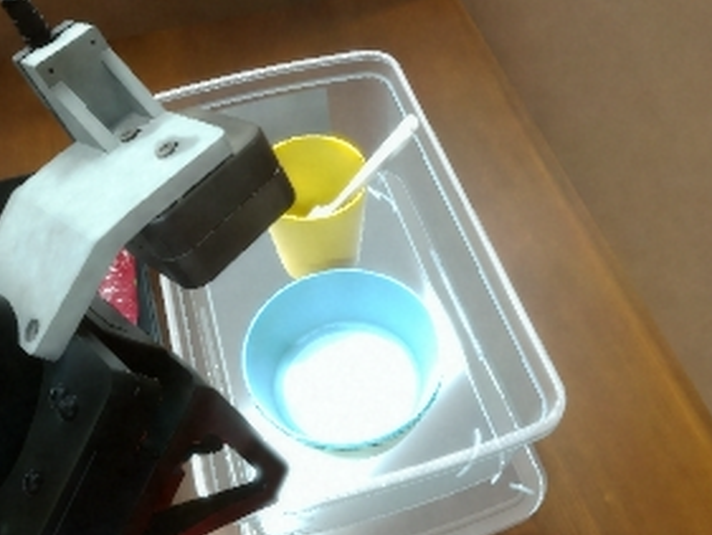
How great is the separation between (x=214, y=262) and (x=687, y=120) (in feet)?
1.144

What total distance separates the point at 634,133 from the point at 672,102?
0.044 meters

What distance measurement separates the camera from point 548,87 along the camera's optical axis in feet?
1.892

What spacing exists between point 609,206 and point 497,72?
0.209m

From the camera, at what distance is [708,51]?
389 millimetres

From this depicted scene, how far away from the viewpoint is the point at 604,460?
40.4 cm

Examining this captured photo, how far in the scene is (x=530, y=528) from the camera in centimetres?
37.7

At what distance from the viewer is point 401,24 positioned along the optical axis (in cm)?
71.2

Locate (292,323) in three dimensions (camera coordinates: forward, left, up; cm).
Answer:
(42.8, 4.1, -4.1)

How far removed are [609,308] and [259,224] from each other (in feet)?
1.221

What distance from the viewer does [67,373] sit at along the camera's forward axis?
5.94 inches

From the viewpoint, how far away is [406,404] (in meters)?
0.408

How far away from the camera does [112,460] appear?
0.468 ft

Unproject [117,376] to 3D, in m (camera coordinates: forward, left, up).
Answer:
(0.141, 0.052, -0.025)
